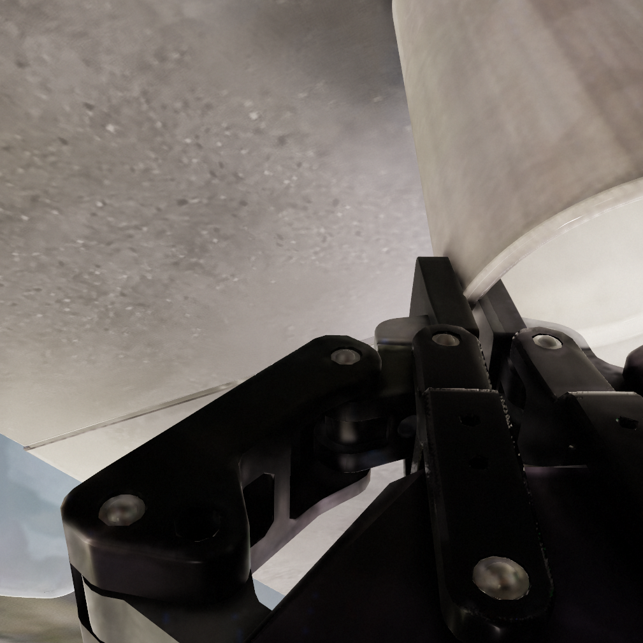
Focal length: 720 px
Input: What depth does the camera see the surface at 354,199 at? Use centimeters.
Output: 34.6
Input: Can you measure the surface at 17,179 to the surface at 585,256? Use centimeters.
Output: 24.5
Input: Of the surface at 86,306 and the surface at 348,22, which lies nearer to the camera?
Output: surface at 348,22
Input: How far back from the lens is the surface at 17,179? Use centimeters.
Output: 32.2
